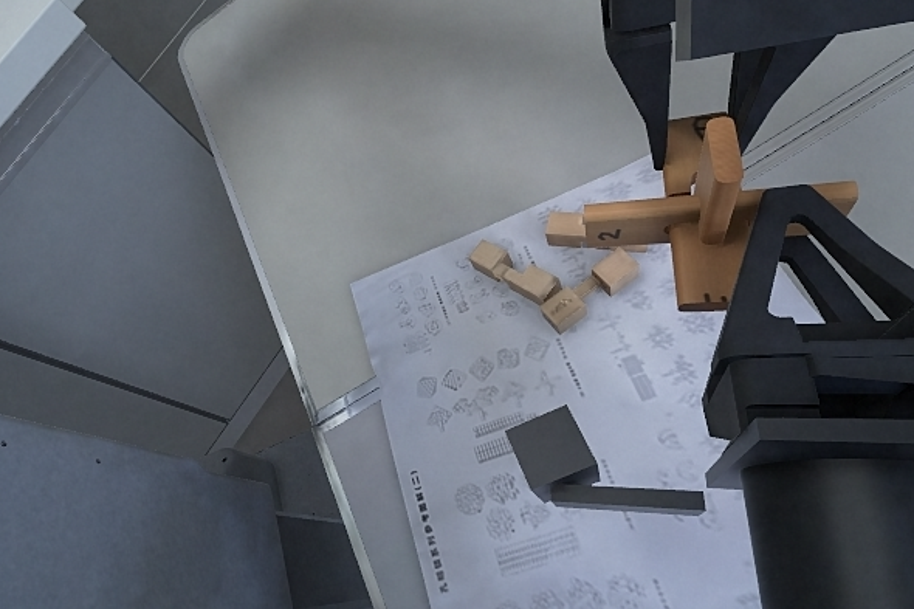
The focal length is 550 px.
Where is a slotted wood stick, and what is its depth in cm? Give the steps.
Pixel: (718, 138)
Edge pixels: (706, 244), (730, 117)
Size in the image = √((730 - 706)² + (244 - 117)²) = 129 px
Actual size ≈ 4.8 cm
Depth = focal length · actual size / size in the image = 550 · 4.8 / 129 = 20.5 cm
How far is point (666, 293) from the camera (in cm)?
37.8
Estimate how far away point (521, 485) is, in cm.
36.2
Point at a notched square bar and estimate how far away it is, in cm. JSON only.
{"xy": [525, 284], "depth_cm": 39.8}
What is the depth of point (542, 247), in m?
0.43
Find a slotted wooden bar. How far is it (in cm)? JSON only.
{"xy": [601, 222], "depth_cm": 23.0}
